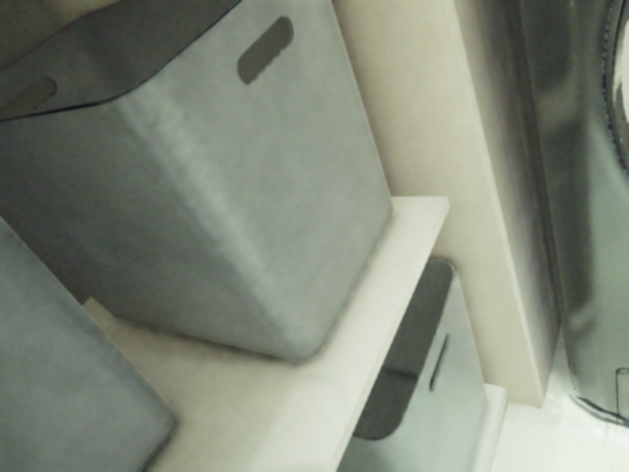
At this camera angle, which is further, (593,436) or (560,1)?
(593,436)

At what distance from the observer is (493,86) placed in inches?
21.55

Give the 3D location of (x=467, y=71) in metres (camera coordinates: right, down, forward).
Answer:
(0.142, -0.153, 0.481)

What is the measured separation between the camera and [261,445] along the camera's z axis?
44.8 centimetres

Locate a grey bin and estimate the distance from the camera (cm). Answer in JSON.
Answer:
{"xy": [254, 135], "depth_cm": 38.2}

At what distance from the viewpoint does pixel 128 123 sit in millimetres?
314

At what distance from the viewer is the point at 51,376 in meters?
0.394

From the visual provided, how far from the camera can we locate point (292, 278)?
44.0 cm

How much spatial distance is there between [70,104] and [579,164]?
1.879 ft

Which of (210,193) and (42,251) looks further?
(42,251)

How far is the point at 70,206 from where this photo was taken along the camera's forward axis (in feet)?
1.468

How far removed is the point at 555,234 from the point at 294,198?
325mm

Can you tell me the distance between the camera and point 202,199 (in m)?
0.356

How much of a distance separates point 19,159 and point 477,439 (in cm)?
71.3

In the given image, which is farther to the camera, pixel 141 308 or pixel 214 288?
pixel 141 308

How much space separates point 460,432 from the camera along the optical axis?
69.9cm

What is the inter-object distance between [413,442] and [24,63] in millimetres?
603

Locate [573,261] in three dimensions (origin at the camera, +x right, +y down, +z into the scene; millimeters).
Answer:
(293, 28, 586)
